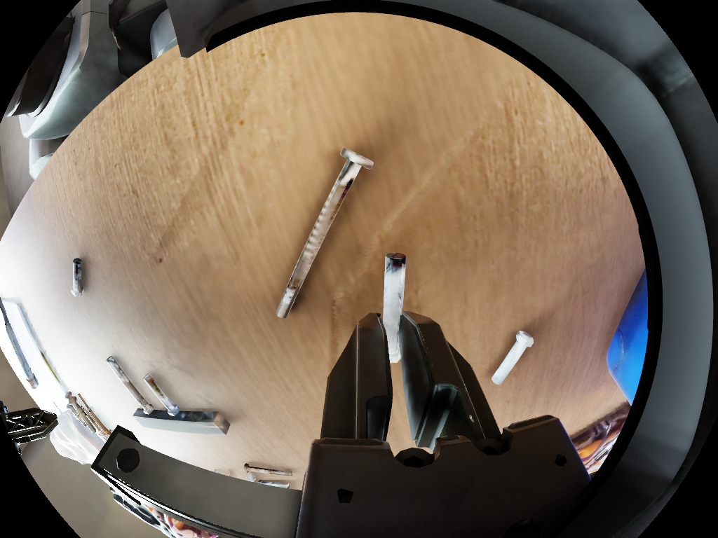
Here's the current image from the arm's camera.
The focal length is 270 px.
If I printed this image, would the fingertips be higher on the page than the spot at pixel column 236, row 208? No
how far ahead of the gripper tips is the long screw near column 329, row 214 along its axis 8 millimetres
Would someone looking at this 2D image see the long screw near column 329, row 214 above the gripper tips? Yes
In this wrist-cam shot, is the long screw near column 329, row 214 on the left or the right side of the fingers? Left
